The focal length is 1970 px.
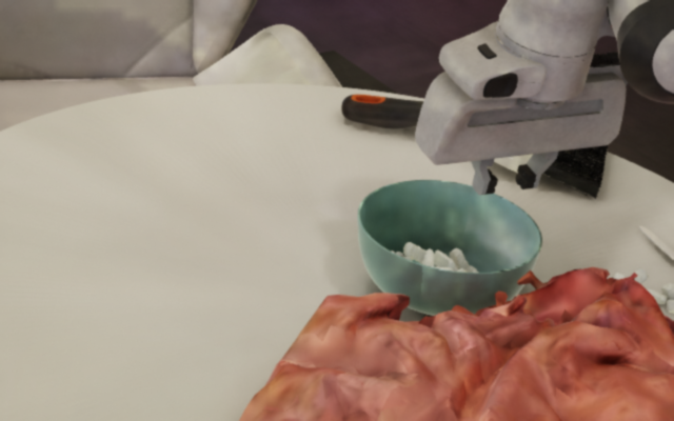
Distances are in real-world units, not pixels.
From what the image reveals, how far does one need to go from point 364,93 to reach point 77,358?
637 millimetres

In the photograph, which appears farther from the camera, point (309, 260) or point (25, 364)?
point (309, 260)

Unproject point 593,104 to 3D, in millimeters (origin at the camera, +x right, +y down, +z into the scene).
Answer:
(232, -96, 1777)

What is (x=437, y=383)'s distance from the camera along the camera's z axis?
157.3 cm

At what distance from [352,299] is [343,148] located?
1.439 ft

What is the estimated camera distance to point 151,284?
1.769 meters

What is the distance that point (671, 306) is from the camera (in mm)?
1842

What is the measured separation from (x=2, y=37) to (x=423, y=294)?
117.6 centimetres

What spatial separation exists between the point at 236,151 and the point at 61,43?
2.691 feet

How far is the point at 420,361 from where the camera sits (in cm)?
158.4

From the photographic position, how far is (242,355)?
1.688m

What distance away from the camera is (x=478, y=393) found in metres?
1.588

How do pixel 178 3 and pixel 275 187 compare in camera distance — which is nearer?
pixel 275 187

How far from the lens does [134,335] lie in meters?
1.693

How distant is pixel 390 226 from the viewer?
73.20 inches

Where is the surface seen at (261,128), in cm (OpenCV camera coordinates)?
(-7.9, -8.6, 206.9)

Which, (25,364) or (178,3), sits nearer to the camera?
(25,364)

